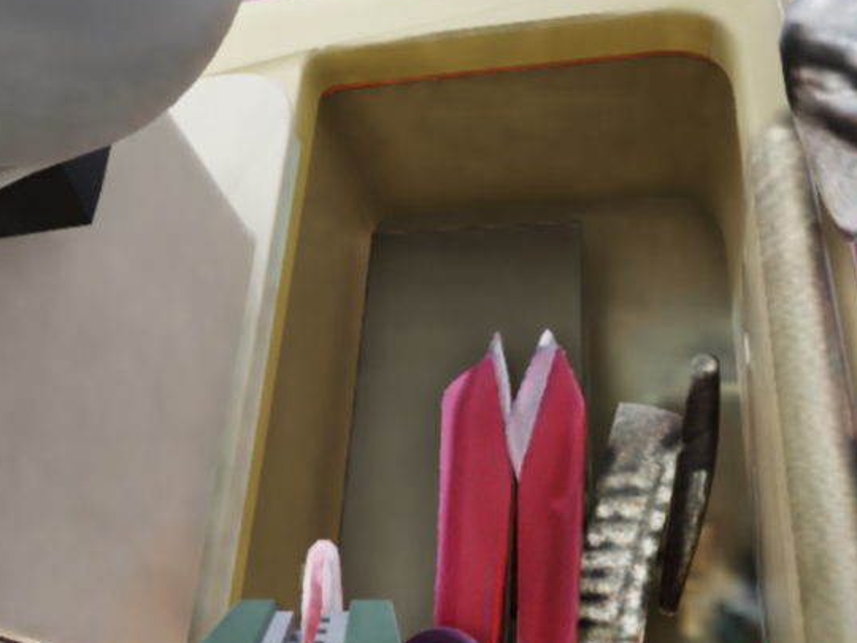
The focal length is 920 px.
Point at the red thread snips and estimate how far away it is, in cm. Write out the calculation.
Pixel: (462, 586)
Endpoints: (436, 571), (580, 577)
Span in the image = sqrt((580 - 436)^2 + (577 - 571)^2) = 144 px
Physical span: about 2.9 cm
Distance = focal length * physical span / span in the image = 920 * 2.9 / 144 = 18.5 cm
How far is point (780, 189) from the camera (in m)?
0.166
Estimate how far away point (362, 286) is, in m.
0.257
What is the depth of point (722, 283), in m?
0.236
